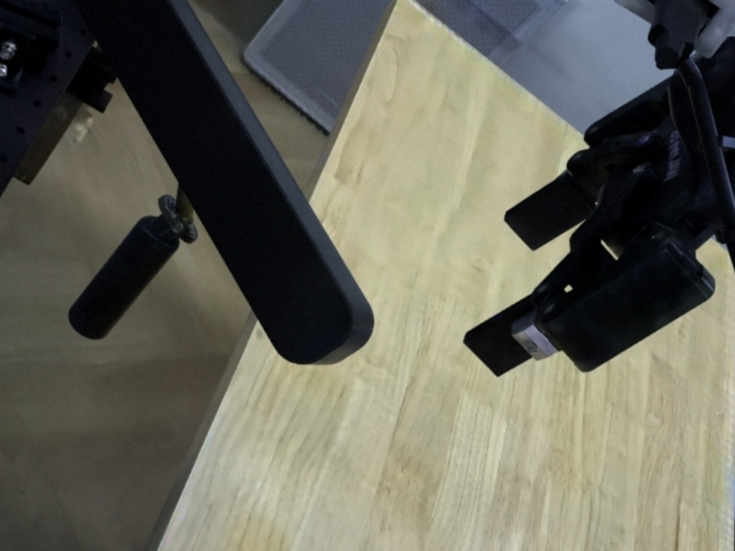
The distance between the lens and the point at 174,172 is 45.1 centimetres.
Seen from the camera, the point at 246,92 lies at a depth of 226.7 centimetres.
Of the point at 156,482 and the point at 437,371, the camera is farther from the point at 156,482.
